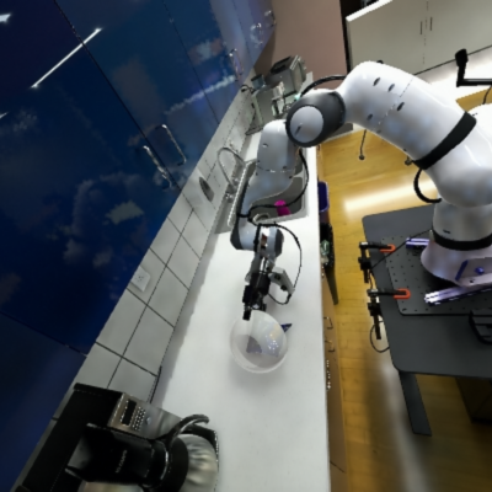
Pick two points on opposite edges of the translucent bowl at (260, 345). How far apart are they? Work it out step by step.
Actual size ≈ 18.1 cm
Edges: (229, 341), (287, 341)
Size in pixels = 287 - 229 = 58 px
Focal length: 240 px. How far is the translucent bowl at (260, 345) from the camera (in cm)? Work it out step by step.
Depth = focal length × actual size / size in pixels = 240 × 18.1 / 58 = 74.9 cm
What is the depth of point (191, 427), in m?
0.762
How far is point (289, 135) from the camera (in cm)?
53.0
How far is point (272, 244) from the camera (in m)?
0.785
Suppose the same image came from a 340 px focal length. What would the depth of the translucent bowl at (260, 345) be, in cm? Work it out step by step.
Depth = focal length × actual size / size in pixels = 340 × 18.1 / 58 = 106.1 cm
